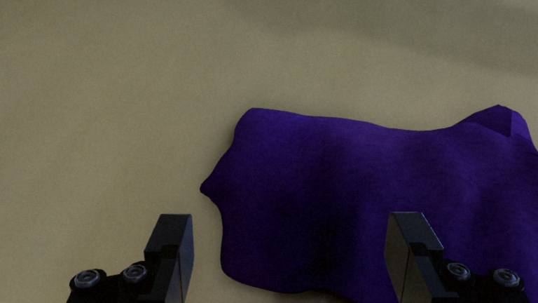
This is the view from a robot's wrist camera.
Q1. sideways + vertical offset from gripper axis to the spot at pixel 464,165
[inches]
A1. right 2.5 inches / up 0.1 inches

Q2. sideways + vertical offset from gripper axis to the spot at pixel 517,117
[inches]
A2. right 3.8 inches / up 0.4 inches

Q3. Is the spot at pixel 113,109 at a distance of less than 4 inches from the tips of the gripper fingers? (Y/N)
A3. N

